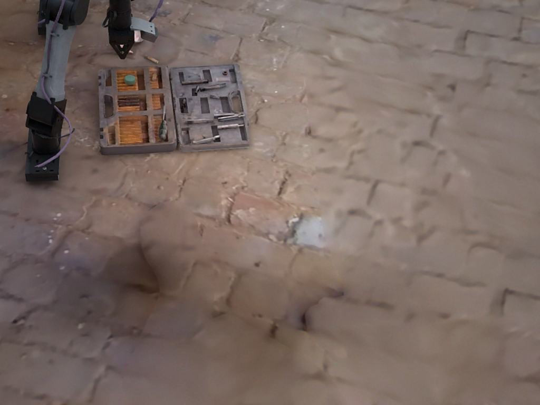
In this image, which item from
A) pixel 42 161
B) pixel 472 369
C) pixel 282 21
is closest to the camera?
pixel 472 369

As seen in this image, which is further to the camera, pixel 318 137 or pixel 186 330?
pixel 318 137

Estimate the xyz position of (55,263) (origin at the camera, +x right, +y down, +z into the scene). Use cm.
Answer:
(-50.5, 14.3, 282.2)

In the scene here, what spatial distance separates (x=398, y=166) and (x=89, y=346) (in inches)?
37.75

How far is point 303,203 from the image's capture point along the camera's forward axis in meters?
3.000

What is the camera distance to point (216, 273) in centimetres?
281.6

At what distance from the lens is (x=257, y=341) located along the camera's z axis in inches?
105.18

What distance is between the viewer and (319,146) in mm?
3158

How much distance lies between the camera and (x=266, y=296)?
2.770m

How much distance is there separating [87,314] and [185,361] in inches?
10.32

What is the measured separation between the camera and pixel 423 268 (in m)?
2.853

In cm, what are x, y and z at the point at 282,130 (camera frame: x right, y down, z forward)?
(3.4, -19.2, 320.1)

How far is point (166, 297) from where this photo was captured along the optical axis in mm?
2758

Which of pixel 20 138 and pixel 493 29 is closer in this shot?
pixel 20 138

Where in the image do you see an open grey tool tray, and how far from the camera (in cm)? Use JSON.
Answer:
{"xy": [146, 117], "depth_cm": 318.3}

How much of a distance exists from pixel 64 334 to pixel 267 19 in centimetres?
130.7

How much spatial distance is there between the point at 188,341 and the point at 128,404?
0.689 feet

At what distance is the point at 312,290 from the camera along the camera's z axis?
278.9cm
